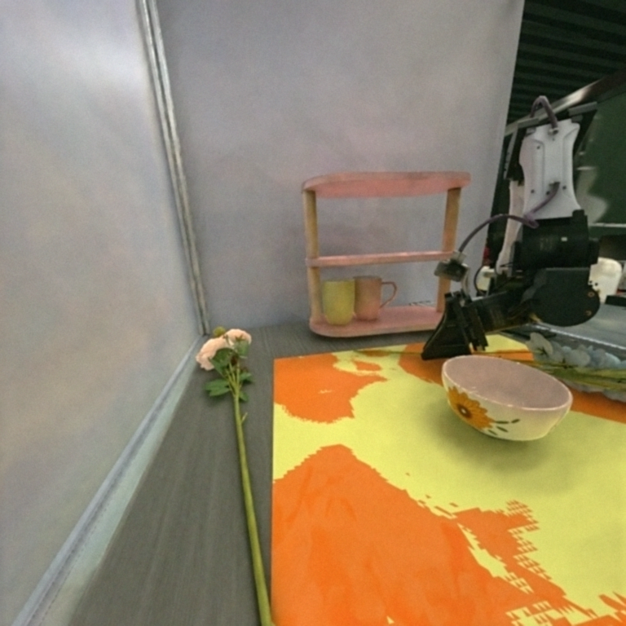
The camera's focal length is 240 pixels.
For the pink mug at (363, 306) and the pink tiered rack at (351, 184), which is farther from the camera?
the pink mug
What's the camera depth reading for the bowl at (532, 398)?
approx. 0.282 meters
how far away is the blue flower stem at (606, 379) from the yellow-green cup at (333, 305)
approx. 0.444 meters
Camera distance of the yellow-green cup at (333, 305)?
approx. 0.572 meters
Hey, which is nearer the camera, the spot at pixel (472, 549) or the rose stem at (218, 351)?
the spot at pixel (472, 549)
